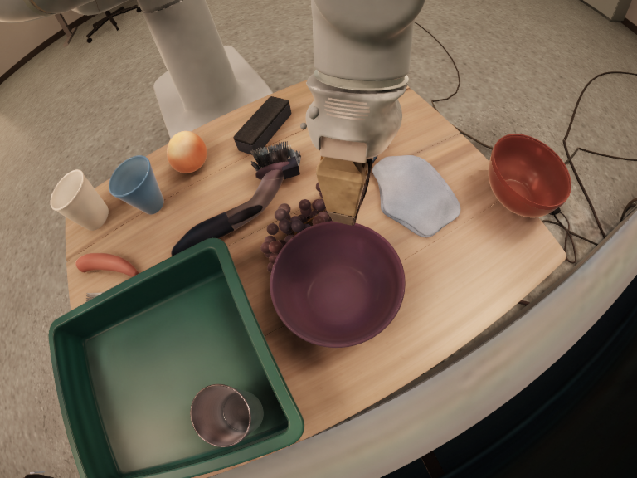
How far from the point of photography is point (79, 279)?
475 mm

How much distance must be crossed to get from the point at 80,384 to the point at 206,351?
0.227 metres

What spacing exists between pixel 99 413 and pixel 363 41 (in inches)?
22.70

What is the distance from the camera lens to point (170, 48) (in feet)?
2.073

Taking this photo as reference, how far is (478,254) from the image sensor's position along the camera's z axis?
43.3 centimetres

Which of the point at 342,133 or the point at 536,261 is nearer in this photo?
the point at 342,133

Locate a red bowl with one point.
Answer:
(532,177)

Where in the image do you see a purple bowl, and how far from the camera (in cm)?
(332, 304), 41.5 cm

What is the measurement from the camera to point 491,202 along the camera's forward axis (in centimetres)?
47.0

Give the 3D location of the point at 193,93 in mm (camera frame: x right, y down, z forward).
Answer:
(-342, -399, 768)

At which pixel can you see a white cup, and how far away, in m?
(70,203), 0.430 m

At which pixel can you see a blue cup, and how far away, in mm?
(136, 192), 436 mm

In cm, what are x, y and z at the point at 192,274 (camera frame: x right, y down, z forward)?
(-17.8, 5.0, 42.4)

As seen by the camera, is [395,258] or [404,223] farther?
[404,223]

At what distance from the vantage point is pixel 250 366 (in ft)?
1.278

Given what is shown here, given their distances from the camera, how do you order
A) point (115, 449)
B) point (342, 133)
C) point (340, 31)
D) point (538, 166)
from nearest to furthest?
point (340, 31) < point (342, 133) < point (115, 449) < point (538, 166)

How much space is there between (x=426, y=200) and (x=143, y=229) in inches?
18.90

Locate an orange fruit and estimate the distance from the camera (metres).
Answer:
(194, 154), 0.514 metres

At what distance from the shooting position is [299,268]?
1.365 ft

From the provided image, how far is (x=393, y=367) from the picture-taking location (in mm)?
377

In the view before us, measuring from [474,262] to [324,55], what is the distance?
35.5 centimetres

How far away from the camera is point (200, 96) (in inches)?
30.71
